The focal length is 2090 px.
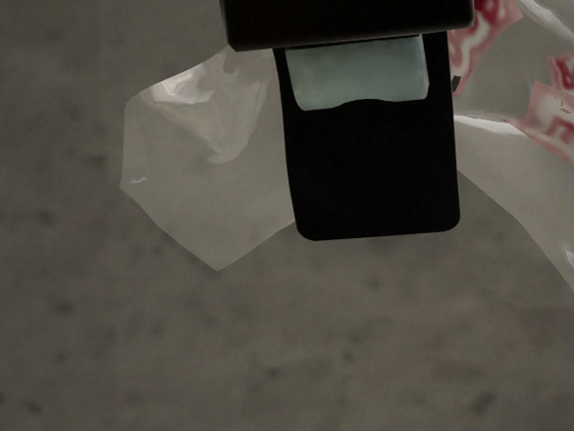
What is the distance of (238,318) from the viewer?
0.964 feet

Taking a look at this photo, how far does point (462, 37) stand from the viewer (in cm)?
30.9

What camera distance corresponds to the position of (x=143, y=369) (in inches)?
11.22

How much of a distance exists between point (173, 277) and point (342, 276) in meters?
0.024

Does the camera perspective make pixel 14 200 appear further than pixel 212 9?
No

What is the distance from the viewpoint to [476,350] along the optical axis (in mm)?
289

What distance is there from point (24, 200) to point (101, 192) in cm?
1.2

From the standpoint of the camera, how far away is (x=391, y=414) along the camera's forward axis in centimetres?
27.8

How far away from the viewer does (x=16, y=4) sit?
36.4 cm

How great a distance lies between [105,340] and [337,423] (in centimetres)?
3.6

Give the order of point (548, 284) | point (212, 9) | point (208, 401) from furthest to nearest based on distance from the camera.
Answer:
1. point (212, 9)
2. point (548, 284)
3. point (208, 401)

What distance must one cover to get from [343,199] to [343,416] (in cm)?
3.0

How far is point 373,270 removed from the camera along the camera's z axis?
30.3cm

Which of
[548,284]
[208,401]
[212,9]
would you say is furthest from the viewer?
[212,9]

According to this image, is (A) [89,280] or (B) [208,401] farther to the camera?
(A) [89,280]

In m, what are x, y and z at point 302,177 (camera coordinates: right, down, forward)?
(0.002, -0.005, 0.266)

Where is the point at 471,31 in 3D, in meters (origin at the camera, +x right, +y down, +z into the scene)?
(0.027, -0.027, 0.306)

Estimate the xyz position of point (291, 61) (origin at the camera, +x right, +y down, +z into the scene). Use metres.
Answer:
(0.001, -0.018, 0.242)

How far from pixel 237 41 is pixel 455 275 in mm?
89

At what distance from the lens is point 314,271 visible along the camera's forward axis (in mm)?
303

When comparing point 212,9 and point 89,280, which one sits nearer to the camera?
point 89,280

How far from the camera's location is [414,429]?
275mm
